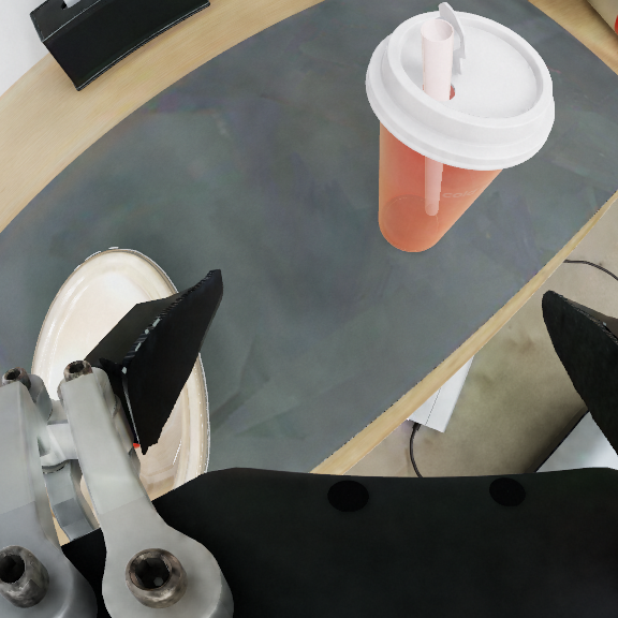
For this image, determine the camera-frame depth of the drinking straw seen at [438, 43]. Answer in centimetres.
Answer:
Approximately 11.2 cm
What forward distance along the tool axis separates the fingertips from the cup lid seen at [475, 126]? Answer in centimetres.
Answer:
Approximately 3.7 cm
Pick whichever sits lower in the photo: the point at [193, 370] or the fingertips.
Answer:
The point at [193, 370]
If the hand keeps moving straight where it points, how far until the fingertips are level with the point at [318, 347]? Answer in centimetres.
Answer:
Approximately 14.5 cm
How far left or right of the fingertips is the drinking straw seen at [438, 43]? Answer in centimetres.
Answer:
Right by 1.7 cm
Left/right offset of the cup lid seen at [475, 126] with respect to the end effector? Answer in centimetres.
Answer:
Right by 3.7 cm
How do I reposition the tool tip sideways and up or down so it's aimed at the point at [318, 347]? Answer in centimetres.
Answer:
Left by 4.0 cm, down by 11.9 cm
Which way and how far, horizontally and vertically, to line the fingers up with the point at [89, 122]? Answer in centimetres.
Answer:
Left by 31.6 cm, up by 7.5 cm
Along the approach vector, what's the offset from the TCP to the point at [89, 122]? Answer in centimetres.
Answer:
Approximately 29.4 cm
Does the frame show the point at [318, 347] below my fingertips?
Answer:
Yes
